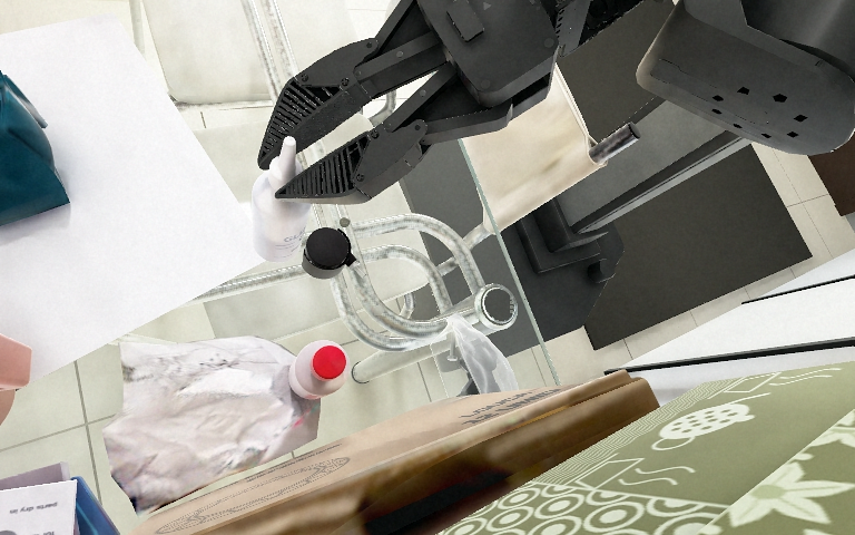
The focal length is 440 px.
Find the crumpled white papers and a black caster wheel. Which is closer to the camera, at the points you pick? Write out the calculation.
Crumpled white papers: at (174, 416), depth: about 33.8 cm
Black caster wheel: at (327, 250), depth: about 40.3 cm
Compare the depths: 33.8 < 40.3
Closer: crumpled white papers
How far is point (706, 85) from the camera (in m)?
0.217
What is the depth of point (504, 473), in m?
0.166
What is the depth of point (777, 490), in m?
0.065
